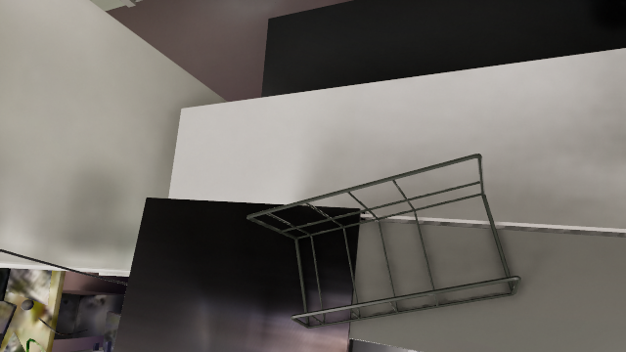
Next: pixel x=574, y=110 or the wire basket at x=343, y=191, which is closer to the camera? the wire basket at x=343, y=191
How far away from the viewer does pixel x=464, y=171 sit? 81.7 centimeters
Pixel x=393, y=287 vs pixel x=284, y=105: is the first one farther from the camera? no
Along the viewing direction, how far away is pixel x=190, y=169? 108.1 centimeters
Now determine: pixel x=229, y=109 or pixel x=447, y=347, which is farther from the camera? pixel x=229, y=109
